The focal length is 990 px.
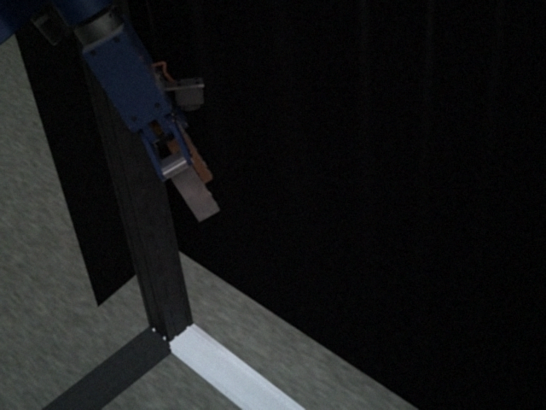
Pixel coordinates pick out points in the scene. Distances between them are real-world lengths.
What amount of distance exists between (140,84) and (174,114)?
0.167 ft

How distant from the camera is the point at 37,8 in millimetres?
1013

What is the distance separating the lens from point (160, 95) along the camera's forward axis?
0.850m

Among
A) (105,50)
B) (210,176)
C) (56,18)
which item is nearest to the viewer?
(105,50)

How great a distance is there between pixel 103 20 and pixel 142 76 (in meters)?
0.058

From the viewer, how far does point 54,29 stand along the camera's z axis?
1158 millimetres

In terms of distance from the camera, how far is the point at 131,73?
840mm

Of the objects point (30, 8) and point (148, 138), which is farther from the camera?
point (30, 8)

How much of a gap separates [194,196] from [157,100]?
9.3cm

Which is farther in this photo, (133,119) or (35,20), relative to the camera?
(35,20)

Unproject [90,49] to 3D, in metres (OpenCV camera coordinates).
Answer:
(-0.153, -0.131, 0.829)

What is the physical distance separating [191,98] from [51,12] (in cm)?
33.2

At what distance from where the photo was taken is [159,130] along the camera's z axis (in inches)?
34.71

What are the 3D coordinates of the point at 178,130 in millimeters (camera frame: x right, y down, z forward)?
(-83, -66, 872)

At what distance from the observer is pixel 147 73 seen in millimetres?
841

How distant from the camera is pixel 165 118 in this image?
2.846 feet

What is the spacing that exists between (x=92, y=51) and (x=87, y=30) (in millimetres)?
26

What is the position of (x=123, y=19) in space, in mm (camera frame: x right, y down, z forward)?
(-131, -162, 862)

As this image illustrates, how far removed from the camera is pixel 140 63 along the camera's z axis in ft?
2.749

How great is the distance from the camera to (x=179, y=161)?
844 millimetres

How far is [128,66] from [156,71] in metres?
0.050

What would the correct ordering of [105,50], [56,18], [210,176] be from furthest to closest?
1. [56,18]
2. [210,176]
3. [105,50]
